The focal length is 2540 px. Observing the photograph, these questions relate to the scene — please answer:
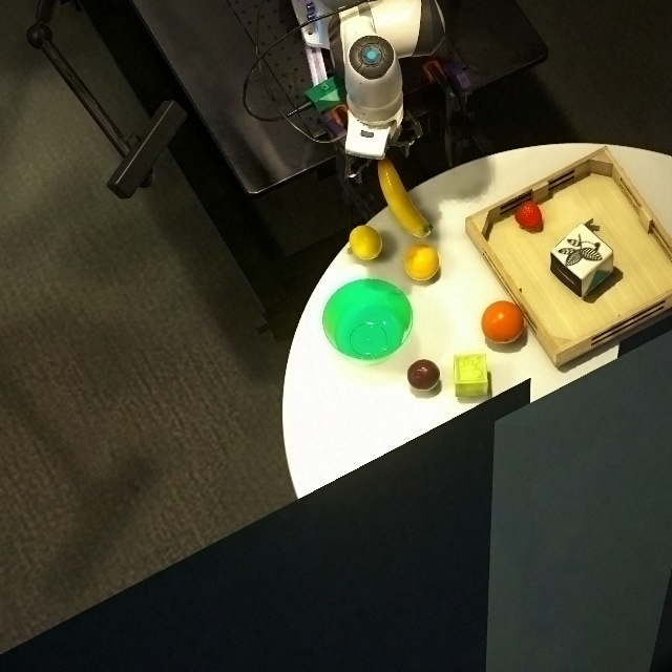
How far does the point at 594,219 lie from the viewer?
4.370 m

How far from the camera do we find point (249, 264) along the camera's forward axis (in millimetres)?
5086

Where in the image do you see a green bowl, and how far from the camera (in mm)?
(372, 333), 4294 mm

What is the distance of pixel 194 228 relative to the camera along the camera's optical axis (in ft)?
17.200

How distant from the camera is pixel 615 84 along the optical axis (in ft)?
17.574

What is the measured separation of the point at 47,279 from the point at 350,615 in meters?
2.840

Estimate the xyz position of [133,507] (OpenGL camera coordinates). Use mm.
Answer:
(-396, -336, -4975)

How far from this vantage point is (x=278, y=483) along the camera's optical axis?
498.6 cm

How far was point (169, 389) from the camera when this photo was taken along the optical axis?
5.084 metres

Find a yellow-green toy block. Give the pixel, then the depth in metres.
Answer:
[471,371], 4.202 metres

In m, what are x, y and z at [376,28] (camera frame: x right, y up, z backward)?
(0.063, 0.477, -3.946)

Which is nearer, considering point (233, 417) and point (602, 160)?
point (602, 160)

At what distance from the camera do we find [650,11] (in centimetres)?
543.4

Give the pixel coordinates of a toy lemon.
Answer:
(368, 235)

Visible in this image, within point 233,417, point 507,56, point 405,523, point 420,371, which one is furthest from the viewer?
point 233,417

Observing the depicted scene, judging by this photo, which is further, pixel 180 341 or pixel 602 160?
pixel 180 341

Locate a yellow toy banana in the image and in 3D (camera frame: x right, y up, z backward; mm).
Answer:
(407, 212), at (123, 211, -4354)

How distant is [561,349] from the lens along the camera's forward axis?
4.212 m

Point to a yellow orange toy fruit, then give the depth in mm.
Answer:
[423, 269], 4297 mm

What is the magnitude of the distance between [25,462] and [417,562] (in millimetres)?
2690

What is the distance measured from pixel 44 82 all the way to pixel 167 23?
92.4 cm

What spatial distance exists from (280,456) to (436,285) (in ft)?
2.630
